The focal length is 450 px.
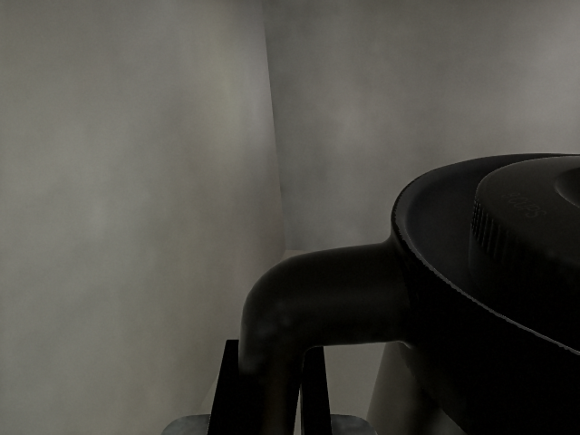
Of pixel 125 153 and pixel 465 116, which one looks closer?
pixel 125 153

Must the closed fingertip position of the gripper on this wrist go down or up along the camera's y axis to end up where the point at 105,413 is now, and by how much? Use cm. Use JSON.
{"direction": "down", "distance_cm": 4.7}

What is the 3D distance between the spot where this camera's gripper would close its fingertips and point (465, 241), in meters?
0.073

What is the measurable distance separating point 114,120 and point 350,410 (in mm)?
230

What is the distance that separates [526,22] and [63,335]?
1.270 feet

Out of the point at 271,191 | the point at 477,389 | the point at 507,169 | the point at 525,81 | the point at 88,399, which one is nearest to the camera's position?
the point at 477,389

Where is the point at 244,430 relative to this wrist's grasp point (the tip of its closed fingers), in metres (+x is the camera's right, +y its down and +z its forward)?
(-0.008, 0.013, -0.017)

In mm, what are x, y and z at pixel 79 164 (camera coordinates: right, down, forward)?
(-90, -23, 190)

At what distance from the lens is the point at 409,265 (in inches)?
4.14

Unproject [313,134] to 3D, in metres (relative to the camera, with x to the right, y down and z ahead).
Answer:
(0.023, -0.082, 0.439)

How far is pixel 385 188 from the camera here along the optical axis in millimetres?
444

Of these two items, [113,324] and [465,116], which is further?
[465,116]

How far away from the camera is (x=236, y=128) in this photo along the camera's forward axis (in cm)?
35.4

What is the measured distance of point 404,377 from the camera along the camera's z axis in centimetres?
12.4

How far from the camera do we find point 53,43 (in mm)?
174

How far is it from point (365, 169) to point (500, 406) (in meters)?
0.366

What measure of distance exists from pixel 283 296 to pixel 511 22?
0.352 m

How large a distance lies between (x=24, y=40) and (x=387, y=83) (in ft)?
1.006

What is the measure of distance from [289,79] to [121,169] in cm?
24.4

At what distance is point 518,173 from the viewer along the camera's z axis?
0.131 meters

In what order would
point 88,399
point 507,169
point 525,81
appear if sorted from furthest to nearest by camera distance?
point 525,81 > point 88,399 > point 507,169

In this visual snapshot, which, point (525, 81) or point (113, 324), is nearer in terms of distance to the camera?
point (113, 324)

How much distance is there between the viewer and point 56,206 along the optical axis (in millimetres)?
179

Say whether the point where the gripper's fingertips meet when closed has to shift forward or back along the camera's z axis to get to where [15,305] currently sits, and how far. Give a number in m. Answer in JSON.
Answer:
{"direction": "forward", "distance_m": 0.021}

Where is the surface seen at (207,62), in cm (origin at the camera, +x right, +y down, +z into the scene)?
(-5.5, -10.4, 30.1)

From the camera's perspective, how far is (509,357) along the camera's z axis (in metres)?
0.081

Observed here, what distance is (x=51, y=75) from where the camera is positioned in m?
0.174
